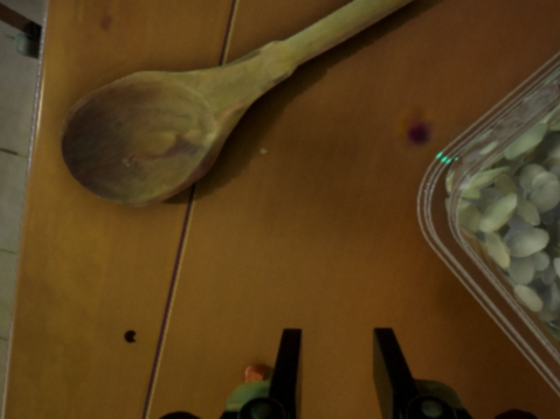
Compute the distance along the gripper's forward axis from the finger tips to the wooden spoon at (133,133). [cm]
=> Around 5.5 centimeters.
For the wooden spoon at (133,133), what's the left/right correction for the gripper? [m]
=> 0.096 meters to the left.
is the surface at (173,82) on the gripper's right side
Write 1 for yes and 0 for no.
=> 0
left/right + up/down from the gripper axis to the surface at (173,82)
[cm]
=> 7.1 centimeters to the left / 10.1 centimeters up.
